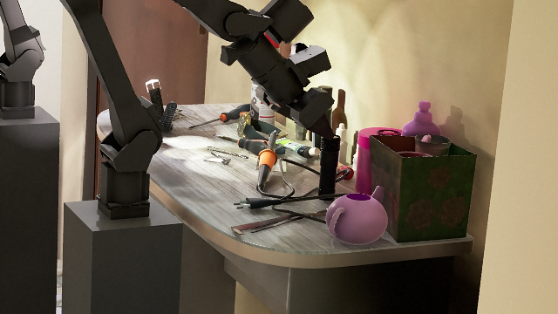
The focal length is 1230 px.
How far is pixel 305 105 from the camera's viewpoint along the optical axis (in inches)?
72.47

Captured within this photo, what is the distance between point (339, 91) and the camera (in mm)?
2251

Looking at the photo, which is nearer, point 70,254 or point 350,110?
point 70,254

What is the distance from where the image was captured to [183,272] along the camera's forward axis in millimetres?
2609

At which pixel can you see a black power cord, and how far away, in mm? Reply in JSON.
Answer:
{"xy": [253, 201], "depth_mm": 1896}

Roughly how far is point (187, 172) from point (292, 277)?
386mm

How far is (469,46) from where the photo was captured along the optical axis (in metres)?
1.867

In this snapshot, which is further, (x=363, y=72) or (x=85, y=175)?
(x=85, y=175)

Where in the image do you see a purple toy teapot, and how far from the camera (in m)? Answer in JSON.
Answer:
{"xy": [343, 222], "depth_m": 1.757}

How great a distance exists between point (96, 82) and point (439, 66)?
1.871 metres

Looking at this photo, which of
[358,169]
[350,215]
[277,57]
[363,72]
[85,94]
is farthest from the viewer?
[85,94]

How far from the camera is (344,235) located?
1.762 metres

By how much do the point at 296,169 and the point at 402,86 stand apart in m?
0.243

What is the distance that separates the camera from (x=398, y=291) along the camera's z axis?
1.867 m

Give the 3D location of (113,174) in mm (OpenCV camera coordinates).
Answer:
(-244, 25, 1819)

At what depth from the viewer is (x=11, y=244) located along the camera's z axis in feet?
7.823

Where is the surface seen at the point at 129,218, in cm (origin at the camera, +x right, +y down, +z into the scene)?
(-22.3, 9.2, 183.6)

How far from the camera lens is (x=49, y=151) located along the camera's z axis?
2.368 metres

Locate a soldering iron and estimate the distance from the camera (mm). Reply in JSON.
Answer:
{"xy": [264, 169], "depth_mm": 2043}

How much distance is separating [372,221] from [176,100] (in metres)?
1.389
